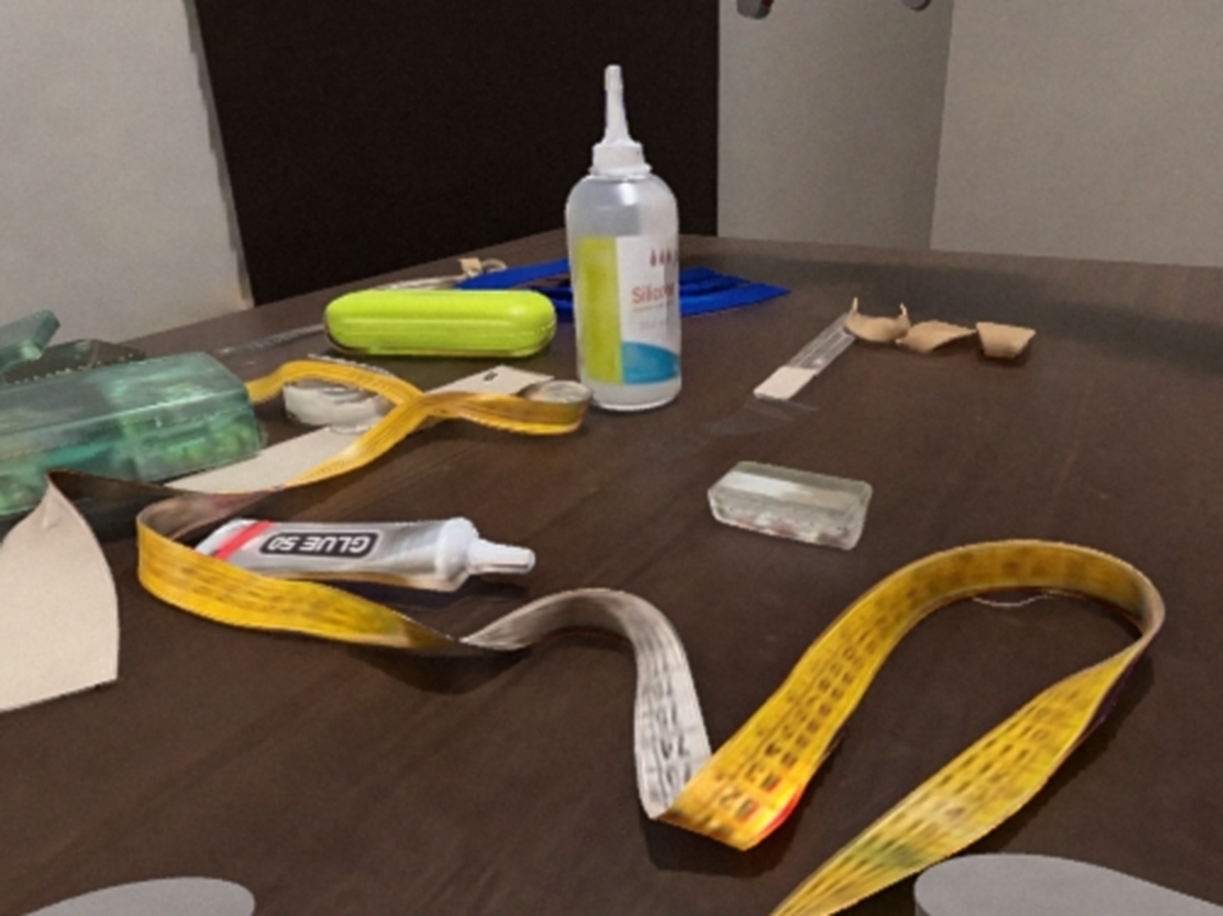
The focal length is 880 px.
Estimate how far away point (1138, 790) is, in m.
0.215
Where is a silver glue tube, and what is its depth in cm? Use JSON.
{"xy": [430, 548], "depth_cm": 30.0}
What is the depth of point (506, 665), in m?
0.270
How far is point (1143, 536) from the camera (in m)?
0.331
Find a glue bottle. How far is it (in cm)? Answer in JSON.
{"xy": [638, 328], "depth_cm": 46.2}
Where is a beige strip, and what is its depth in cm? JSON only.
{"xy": [52, 580], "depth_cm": 31.7}
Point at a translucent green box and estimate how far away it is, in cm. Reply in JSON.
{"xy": [159, 394], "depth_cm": 41.6}
